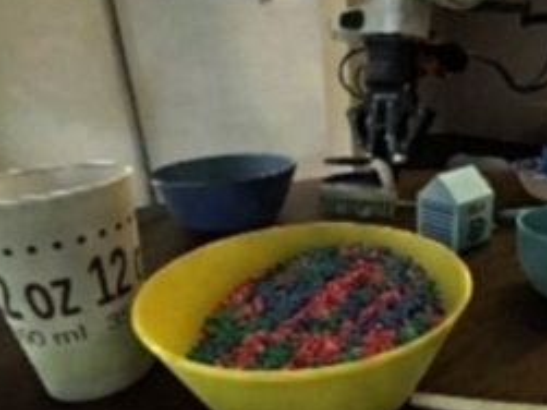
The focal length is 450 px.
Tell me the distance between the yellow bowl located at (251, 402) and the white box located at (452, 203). Estimated: 274 millimeters.
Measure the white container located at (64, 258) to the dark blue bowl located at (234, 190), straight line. My estimate is 265 millimeters.
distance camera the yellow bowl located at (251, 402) Maybe 181 millimeters.
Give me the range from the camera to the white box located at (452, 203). About 382 millimeters from the camera.
